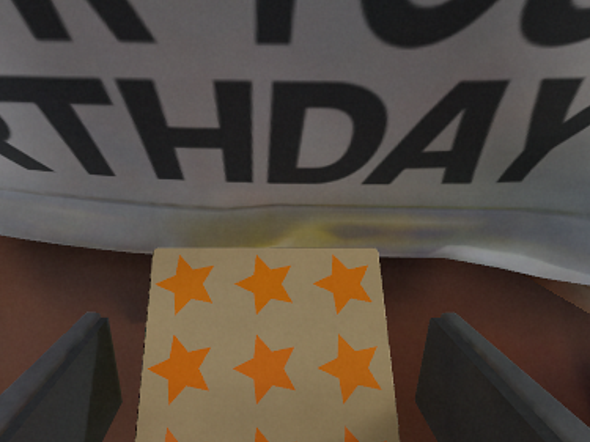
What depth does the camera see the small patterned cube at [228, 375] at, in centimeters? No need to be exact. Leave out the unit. 7
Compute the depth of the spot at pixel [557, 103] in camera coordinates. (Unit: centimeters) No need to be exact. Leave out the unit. 6
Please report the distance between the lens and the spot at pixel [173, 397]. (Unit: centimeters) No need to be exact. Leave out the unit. 6
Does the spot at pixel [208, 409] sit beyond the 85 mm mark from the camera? no
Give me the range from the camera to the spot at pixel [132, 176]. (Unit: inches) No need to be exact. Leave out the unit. 3
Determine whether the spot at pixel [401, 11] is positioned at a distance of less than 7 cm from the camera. yes
